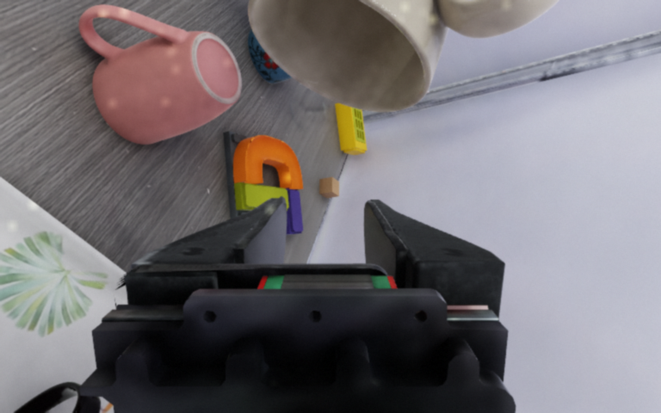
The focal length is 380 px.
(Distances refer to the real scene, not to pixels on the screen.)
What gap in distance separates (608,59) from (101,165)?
0.843m

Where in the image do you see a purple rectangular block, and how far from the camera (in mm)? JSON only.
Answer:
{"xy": [292, 228], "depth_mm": 531}

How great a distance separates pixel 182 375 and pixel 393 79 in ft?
0.618

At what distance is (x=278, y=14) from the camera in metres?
0.202

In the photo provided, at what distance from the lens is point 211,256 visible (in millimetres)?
92

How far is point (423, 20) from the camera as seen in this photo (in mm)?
152

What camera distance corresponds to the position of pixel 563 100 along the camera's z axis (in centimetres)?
69.8

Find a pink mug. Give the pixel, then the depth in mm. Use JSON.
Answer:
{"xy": [158, 106], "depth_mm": 306}

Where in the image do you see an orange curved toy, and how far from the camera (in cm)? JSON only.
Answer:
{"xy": [273, 153], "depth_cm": 52.2}

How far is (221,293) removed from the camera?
0.239 ft

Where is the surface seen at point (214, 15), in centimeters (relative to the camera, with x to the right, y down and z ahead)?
(-14.4, -23.8, 47.9)

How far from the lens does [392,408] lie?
0.071 m

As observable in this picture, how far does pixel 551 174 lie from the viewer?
0.578 meters

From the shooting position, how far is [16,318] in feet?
0.818

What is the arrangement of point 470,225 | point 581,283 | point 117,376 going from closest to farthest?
point 117,376 < point 581,283 < point 470,225

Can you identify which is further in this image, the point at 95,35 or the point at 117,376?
the point at 95,35

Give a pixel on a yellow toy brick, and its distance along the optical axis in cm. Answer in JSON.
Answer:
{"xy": [355, 138], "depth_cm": 76.7}

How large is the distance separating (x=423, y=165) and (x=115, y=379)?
69.3cm

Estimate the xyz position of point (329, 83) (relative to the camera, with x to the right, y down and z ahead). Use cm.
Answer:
(-0.1, -7.3, 22.8)

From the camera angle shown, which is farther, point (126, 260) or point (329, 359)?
point (126, 260)

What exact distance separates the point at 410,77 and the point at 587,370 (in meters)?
0.351
